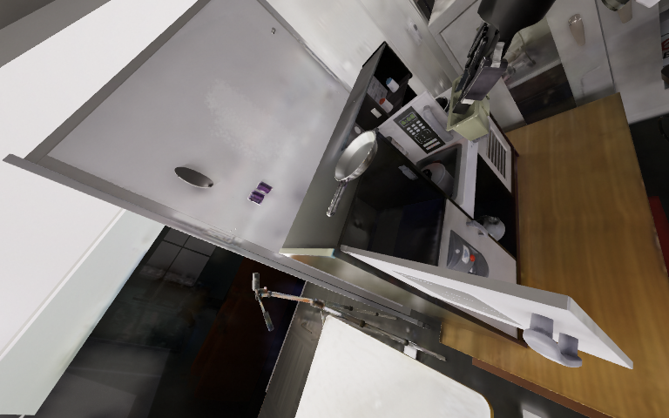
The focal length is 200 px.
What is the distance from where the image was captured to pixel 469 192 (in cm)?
67.5

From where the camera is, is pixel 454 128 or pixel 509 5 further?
pixel 454 128

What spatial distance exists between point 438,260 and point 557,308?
1.329ft

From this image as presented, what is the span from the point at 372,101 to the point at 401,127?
0.309 m

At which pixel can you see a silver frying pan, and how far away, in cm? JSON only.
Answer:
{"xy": [345, 170], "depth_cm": 46.7}

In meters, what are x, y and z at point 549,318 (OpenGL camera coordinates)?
(0.175, -0.089, -0.162)

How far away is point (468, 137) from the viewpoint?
0.356 metres

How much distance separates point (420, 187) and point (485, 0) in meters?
0.388

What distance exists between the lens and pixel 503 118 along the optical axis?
47.86 inches

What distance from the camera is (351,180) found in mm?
428

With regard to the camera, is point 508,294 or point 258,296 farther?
point 258,296

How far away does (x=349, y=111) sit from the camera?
715mm

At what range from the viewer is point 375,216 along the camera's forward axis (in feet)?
2.575

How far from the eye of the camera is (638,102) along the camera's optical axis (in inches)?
37.54

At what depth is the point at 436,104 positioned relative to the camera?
0.400 m

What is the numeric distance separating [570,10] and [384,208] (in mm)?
1069

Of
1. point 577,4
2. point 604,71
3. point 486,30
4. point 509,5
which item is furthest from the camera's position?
point 604,71

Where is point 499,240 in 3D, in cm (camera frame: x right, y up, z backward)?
(71.5, -13.8, -86.5)
